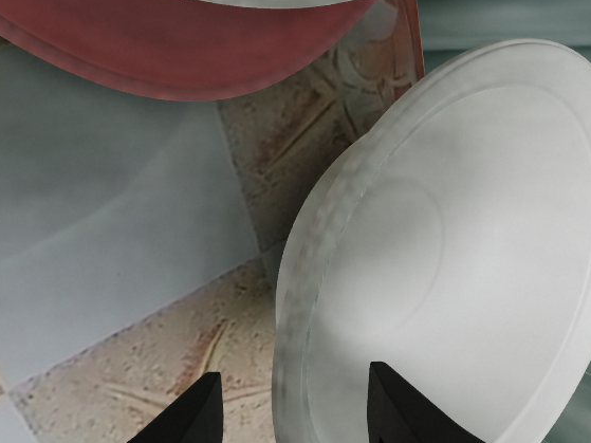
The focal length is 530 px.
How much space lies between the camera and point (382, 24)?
15.1 cm

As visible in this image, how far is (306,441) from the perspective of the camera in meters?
0.112

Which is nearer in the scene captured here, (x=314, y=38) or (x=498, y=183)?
(x=314, y=38)

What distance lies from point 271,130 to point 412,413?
0.085 m

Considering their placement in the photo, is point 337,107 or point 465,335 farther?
point 465,335

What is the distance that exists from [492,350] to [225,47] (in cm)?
14.7

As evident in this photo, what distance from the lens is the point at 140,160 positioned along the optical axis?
12.1 centimetres

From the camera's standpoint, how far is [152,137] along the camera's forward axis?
122 mm

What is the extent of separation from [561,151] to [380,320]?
78 mm

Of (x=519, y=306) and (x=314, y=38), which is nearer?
(x=314, y=38)

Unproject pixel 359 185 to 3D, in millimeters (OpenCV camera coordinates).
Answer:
(12, -7, 99)

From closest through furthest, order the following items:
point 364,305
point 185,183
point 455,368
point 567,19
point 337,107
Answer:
point 185,183 → point 337,107 → point 364,305 → point 455,368 → point 567,19

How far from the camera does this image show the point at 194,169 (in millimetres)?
130

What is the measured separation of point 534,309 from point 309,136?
4.18 inches

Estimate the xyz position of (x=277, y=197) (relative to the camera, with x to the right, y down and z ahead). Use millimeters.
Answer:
(-5, -7, 146)

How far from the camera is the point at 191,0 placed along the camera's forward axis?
103mm

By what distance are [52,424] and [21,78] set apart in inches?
3.15

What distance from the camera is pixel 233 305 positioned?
0.147m

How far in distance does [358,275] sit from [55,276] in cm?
8.8

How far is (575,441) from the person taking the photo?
68.1cm

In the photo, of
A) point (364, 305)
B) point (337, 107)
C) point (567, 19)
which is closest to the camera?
point (337, 107)

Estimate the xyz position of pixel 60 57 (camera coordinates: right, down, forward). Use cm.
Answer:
(-3.3, -2.3, 7.4)

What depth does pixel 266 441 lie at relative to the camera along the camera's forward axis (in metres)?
0.168
